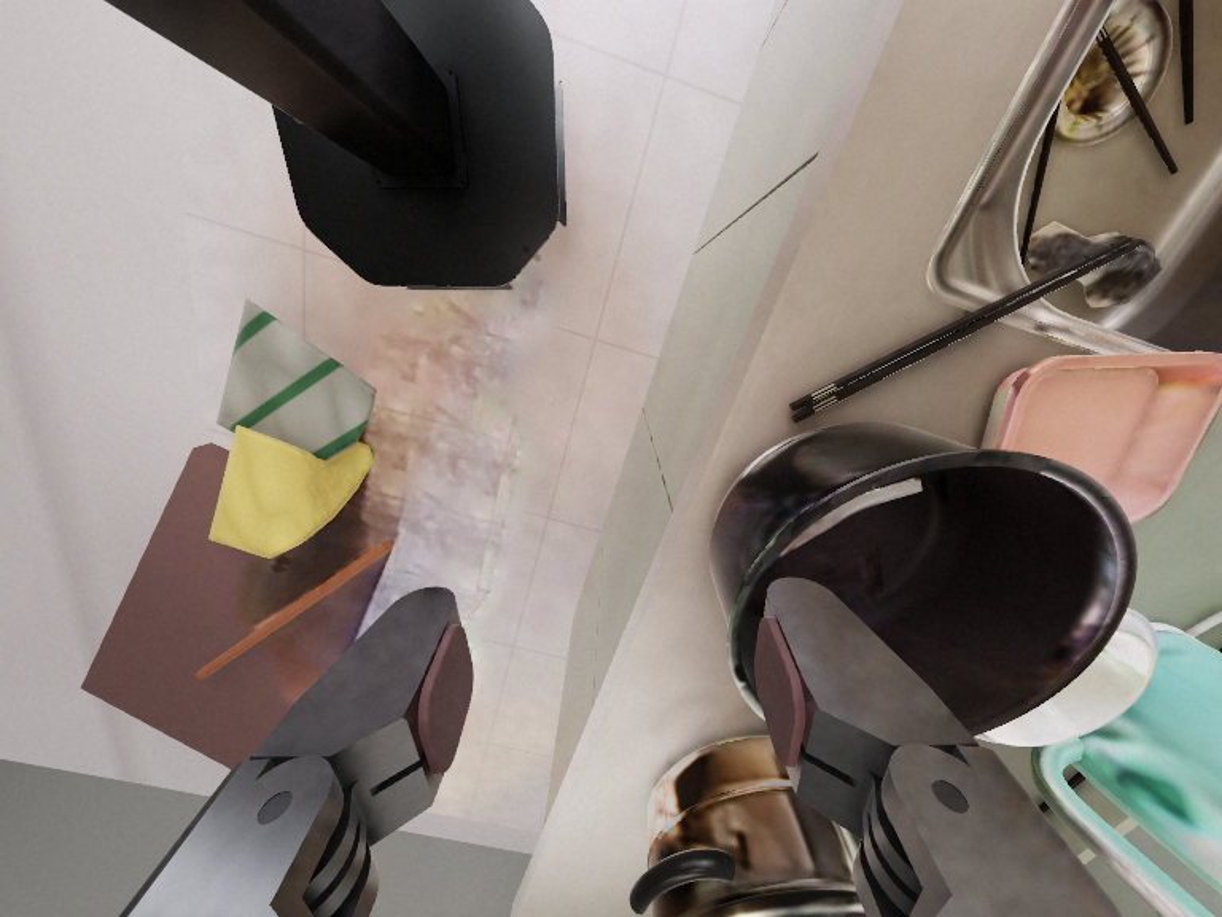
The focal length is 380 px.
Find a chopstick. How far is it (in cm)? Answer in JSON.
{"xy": [1044, 290], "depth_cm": 26.1}
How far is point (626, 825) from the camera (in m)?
0.506
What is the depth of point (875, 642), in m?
0.099
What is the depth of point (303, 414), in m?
0.989
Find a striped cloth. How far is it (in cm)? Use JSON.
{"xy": [312, 386], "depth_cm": 96.4}
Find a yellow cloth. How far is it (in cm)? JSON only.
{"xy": [261, 500], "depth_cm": 98.4}
